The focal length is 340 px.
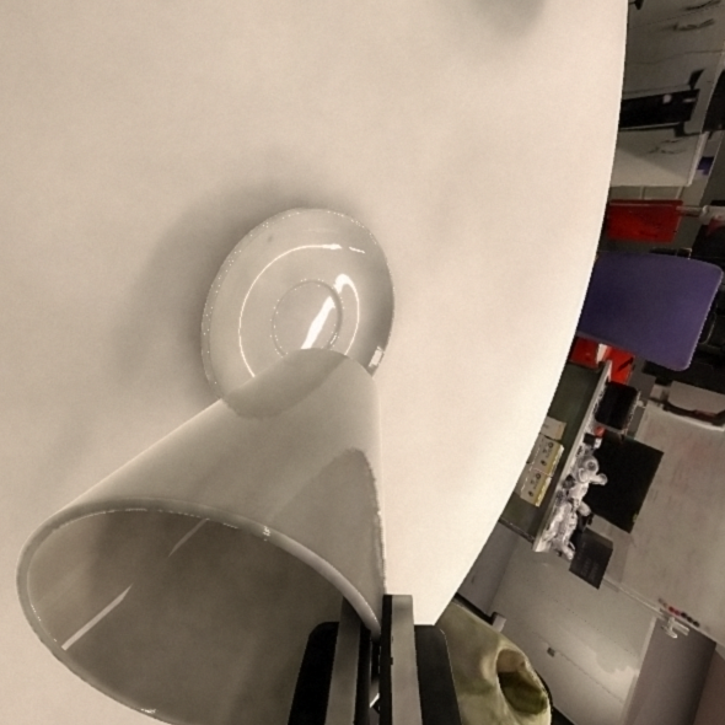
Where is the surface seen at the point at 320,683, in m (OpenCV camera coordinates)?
(-0.008, 0.060, 0.069)

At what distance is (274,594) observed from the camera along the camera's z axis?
0.132 metres

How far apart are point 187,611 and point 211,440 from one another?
2.96 inches

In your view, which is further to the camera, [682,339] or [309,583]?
[682,339]

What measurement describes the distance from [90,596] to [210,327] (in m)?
0.104

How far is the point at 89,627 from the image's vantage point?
103mm

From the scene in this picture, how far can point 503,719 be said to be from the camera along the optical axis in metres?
1.120

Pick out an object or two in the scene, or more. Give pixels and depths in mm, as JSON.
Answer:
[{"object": "purple chair", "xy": [656, 302], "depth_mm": 1337}, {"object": "white mug", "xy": [232, 498], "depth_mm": 70}]

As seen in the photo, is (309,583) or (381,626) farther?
(309,583)

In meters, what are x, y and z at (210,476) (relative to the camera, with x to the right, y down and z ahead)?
(-0.031, 0.023, 0.074)

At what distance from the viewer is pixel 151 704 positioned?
4.13 inches

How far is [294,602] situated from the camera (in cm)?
12.8

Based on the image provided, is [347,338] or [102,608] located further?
[347,338]

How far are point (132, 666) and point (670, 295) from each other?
6.110 feet

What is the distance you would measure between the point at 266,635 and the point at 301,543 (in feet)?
0.262

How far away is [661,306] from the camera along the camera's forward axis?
52.29 inches

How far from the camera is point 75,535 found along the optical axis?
93 mm

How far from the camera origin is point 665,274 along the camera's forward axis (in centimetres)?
132.9
